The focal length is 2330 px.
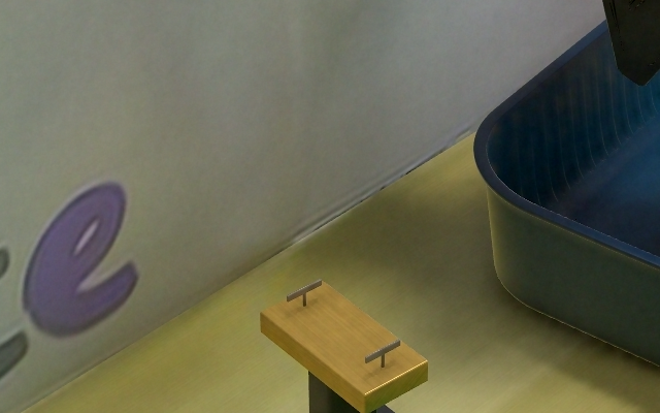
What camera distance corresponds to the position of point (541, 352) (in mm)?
922

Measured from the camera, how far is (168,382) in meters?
0.909

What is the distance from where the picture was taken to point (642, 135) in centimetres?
103.5

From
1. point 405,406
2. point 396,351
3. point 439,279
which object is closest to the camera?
point 396,351

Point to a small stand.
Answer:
(338, 369)

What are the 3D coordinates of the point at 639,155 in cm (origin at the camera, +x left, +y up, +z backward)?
(-13.6, 2.2, -102.5)

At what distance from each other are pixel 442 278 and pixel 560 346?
63 mm

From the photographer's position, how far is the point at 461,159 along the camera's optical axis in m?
1.028

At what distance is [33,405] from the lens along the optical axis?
0.899m

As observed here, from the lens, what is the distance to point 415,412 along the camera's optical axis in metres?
0.894

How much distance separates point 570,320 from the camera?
0.928m

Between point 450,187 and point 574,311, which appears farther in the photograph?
point 450,187

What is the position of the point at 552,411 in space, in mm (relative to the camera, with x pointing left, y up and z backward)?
(-85, -78, -894)

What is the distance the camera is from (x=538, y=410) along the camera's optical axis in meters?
0.894

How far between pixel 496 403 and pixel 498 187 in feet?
0.274

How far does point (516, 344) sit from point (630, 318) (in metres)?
0.050

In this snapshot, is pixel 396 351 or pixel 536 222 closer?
pixel 396 351

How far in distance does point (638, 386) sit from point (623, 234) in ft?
0.309
